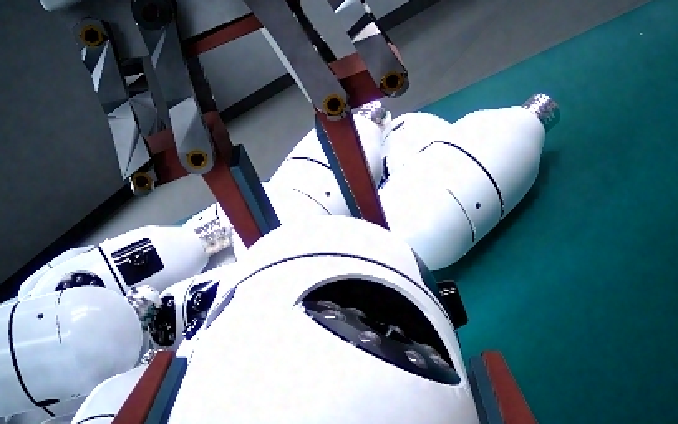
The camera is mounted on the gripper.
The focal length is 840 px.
| greater camera distance (point <229, 363>, point <239, 164>) | point <239, 164> |
| 3D distance between point <171, 338> and point <239, 164> (cm) | 34.7 |
| proximity winner point <93, 14> vs point <350, 275> | point <350, 275> |
